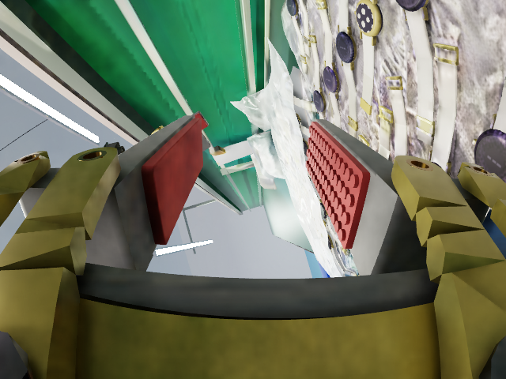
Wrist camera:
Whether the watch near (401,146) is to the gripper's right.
yes
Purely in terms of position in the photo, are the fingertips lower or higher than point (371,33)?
The fingertips are lower in the photo.
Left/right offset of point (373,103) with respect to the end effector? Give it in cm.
Around 12.1 cm to the right.
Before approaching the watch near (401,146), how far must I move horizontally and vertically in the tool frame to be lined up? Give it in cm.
It's 13.1 cm to the right and 2.6 cm down in the gripper's frame.
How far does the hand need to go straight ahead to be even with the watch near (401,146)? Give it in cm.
Looks like 9.5 cm.
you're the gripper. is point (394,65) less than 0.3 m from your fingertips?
yes
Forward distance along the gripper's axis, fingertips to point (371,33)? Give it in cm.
About 11.3 cm.
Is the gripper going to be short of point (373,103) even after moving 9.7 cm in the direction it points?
yes
